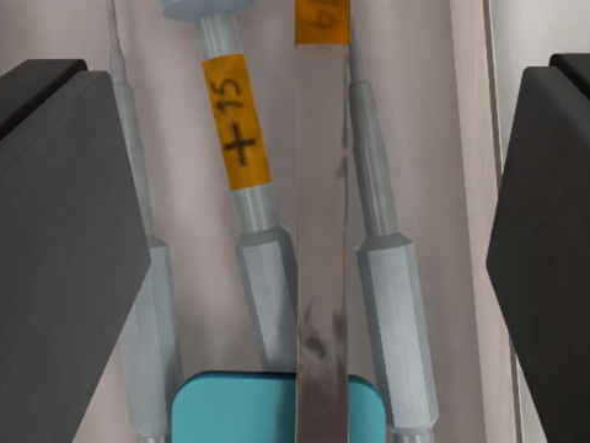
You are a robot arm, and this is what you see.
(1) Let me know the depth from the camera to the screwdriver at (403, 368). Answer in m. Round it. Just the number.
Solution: 0.10
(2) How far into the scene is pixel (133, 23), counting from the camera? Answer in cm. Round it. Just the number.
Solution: 11
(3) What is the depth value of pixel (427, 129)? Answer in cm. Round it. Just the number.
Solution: 11
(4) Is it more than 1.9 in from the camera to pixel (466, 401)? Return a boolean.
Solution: True
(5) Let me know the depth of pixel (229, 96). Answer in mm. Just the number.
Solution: 101
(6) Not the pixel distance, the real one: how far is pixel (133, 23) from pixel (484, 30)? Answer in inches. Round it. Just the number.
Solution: 3
